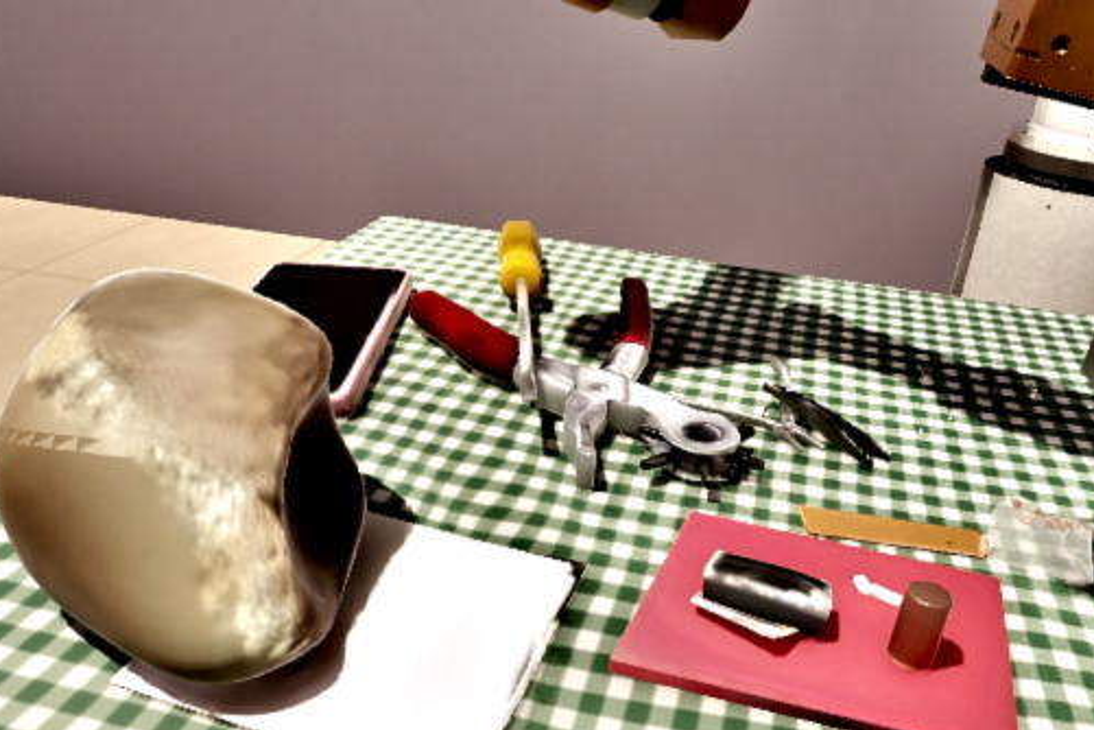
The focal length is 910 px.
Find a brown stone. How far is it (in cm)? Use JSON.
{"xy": [112, 449], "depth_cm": 24.8}
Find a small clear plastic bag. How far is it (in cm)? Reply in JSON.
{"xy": [1053, 549], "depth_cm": 36.1}
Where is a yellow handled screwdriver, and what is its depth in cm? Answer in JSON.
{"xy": [512, 241], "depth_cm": 56.7}
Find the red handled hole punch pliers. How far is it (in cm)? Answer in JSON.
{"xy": [566, 390], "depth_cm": 42.0}
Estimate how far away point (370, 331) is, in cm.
47.2
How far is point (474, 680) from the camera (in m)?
0.278
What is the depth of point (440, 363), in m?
0.473
